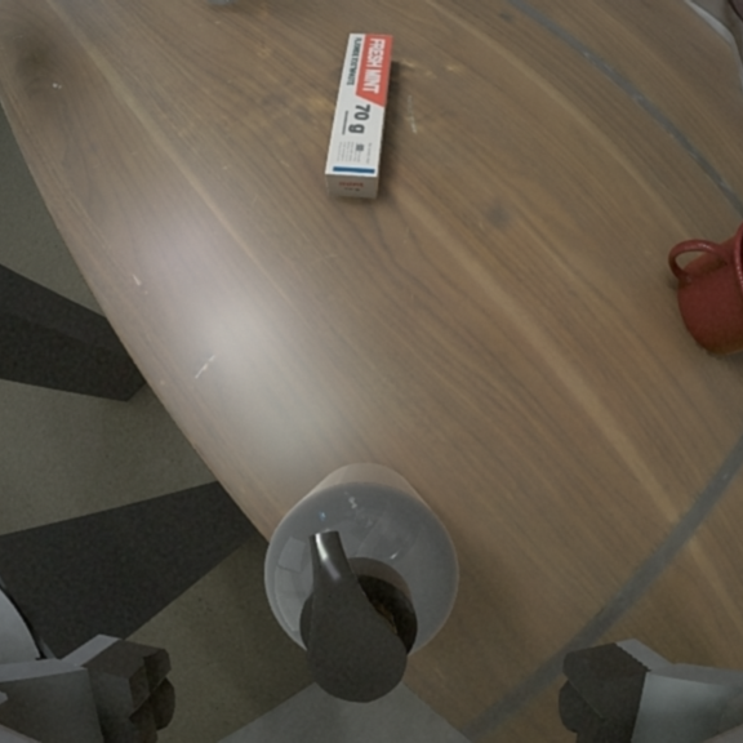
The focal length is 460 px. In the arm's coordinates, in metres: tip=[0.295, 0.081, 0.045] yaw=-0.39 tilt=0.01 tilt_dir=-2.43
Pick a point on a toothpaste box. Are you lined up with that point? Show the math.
Toothpaste box: at (350, 164)
Going straight down, the gripper lands at: (366, 663)
Gap right in the image ~ -0.014 m
Gap up in the image ~ 0.223 m
Image right, in the arm's axes = (cos(yaw), sin(yaw)) = (cos(-0.39), sin(-0.39)) = (0.925, -0.380)
Image up, in the arm's axes = (-sin(yaw), cos(yaw)) = (0.380, 0.925)
Move = gap right * image right + gap up * image up = -0.014 * (0.925, -0.380) + 0.223 * (0.380, 0.925) = (0.072, 0.212) m
Target = tip + move = (0.295, 0.081) + (0.072, 0.212) = (0.367, 0.293) m
Length of the move = sqrt(0.072**2 + 0.212**2) = 0.224 m
Lined up (within 0.02 m)? 0.224 >= 0.02, so no
